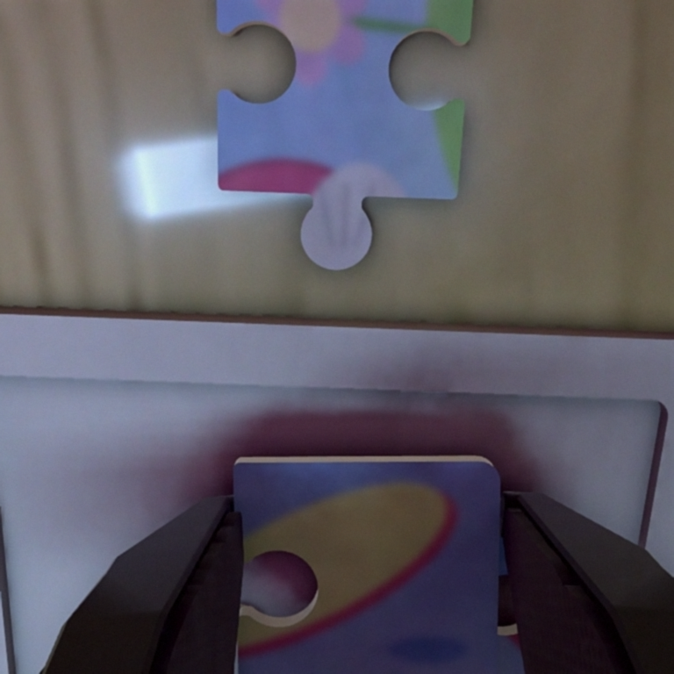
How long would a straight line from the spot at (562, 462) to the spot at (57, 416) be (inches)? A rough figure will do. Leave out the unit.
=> 3
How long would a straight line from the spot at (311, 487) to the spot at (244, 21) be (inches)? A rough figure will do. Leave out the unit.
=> 2
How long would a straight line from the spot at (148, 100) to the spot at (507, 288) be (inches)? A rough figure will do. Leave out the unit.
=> 2
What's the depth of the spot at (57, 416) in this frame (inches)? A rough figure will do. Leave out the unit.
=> 4
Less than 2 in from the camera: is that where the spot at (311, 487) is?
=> no
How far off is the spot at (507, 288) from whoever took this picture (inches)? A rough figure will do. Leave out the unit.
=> 4
